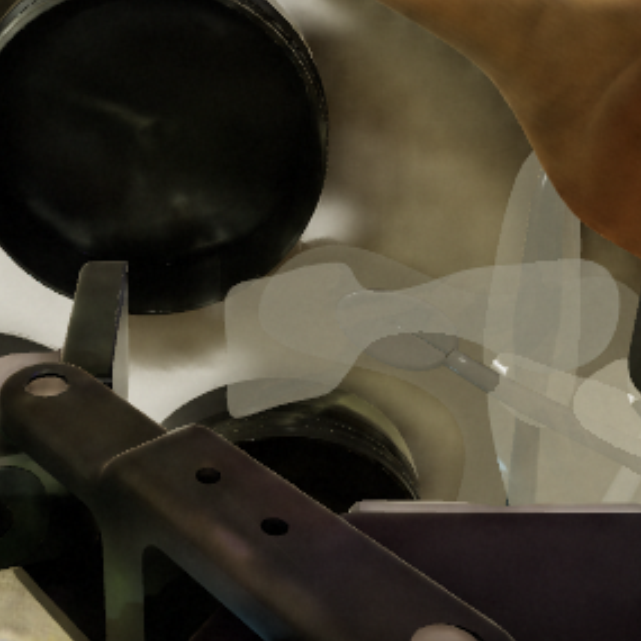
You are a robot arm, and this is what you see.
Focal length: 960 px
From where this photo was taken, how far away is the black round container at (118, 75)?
24.5 cm

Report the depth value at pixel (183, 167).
26.2 cm

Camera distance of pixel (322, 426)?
29.4 cm

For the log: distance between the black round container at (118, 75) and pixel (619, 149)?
13.3 cm

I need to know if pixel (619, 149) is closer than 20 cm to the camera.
no

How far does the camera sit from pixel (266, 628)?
8.0 cm

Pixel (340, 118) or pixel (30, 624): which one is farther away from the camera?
pixel (340, 118)

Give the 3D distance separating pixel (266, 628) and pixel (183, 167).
19.7 cm

